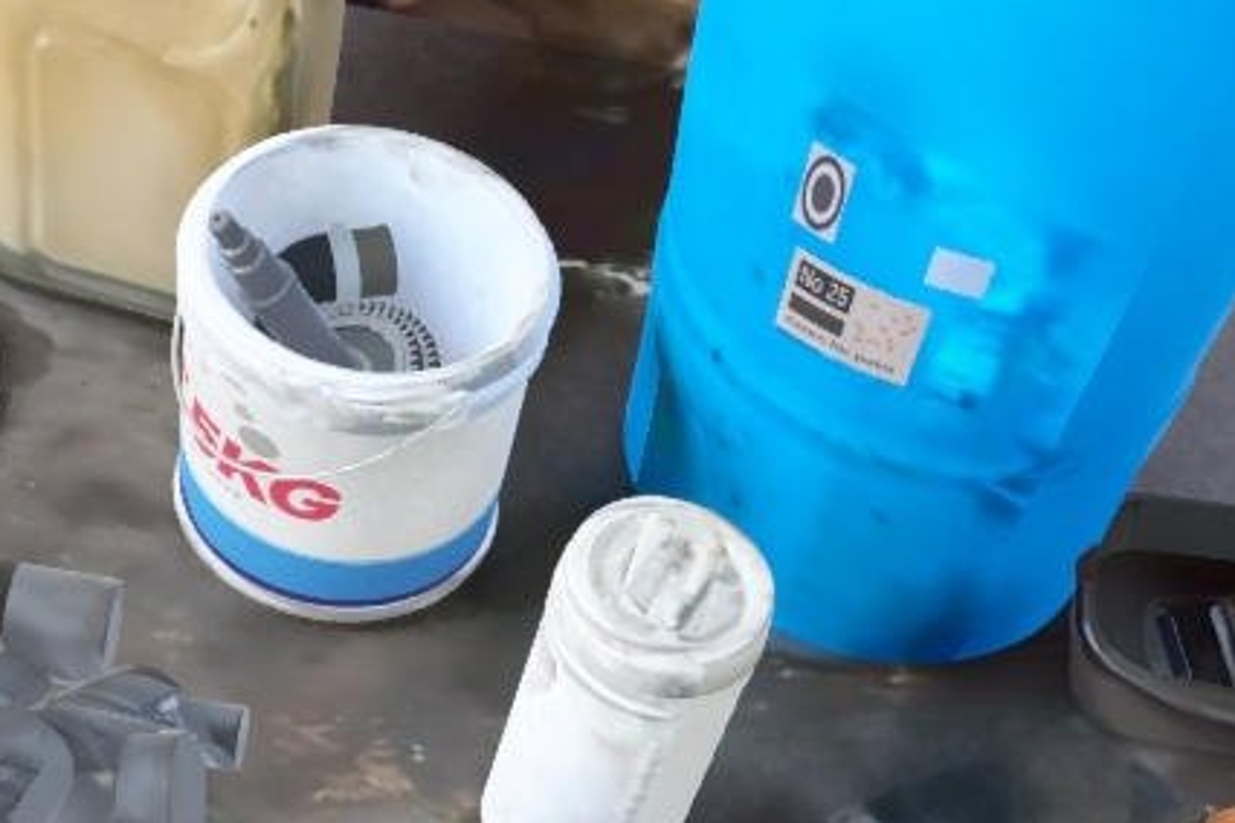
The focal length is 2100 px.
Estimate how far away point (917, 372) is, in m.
1.002
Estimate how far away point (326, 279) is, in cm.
108.3
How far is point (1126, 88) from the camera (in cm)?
86.3
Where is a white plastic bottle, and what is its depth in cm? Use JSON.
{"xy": [642, 621], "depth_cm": 90.2}
